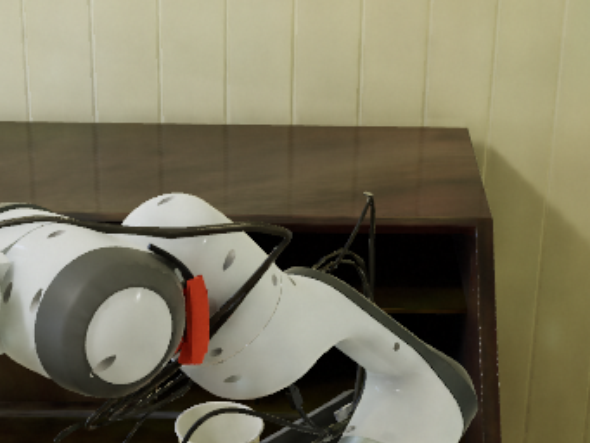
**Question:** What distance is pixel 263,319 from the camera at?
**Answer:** 1.15 m

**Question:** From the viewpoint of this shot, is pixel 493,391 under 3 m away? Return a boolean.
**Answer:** true

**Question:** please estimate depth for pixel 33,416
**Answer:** 1.76 m

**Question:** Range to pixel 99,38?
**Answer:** 1.89 m

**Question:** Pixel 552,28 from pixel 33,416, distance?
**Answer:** 0.79 m

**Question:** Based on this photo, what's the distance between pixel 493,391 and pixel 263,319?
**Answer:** 0.53 m

